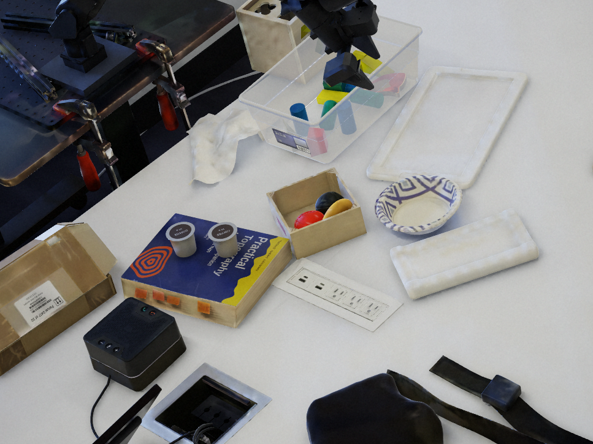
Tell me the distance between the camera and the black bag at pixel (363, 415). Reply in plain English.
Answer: Its depth is about 8.8 ft.
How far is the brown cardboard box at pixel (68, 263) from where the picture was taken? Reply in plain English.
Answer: About 10.1 ft from the camera.
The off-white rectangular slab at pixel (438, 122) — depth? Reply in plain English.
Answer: 10.7 ft, roughly.
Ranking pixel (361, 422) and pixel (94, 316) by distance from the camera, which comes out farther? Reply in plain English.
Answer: Farther: pixel (94, 316)
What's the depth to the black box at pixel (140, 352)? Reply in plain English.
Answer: Around 9.4 ft.
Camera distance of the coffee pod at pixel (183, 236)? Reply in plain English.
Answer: That's 10.0 ft.
